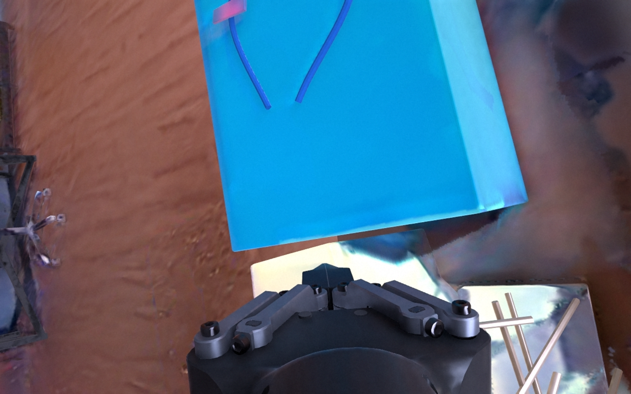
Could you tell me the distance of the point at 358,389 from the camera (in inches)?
2.94

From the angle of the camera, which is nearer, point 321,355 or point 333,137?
point 321,355

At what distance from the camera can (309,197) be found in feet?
0.94

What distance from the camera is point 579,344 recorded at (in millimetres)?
302

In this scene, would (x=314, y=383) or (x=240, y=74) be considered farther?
(x=240, y=74)

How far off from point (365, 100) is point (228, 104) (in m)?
0.14

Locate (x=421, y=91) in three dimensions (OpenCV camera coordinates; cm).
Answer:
(6.5, -6.5, 23.5)

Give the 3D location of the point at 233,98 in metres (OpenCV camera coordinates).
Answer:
(-0.073, -0.088, 0.340)

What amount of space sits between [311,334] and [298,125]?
0.646 ft

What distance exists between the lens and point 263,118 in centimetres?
31.7

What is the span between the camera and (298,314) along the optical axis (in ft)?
0.45

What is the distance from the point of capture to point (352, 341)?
0.12 m

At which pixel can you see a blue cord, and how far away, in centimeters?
(235, 7), 32.9 centimeters

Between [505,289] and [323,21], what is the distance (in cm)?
27.0

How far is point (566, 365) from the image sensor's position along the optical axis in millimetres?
307

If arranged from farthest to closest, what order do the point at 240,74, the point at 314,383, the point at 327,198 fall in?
the point at 240,74 > the point at 327,198 > the point at 314,383

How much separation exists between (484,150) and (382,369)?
20.7 cm

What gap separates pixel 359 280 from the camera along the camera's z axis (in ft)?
0.50
